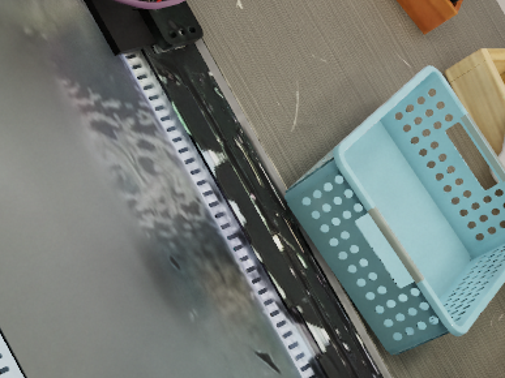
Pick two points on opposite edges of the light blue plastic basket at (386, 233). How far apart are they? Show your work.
Physical span: about 21.1 cm
Edge pixels: (357, 127), (481, 311)
Span in pixels = sqrt((481 - 357)^2 + (311 - 127)^2) = 222 px
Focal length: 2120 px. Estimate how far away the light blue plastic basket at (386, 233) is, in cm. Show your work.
Depth = focal length * physical span / span in pixels = 2120 * 21.1 / 222 = 201.5 cm
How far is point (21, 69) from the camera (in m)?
1.769
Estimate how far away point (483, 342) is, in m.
2.168
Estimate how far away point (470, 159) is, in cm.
235.7
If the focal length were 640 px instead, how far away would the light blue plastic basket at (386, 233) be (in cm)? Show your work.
Depth = focal length * physical span / span in pixels = 640 * 21.1 / 222 = 60.8 cm
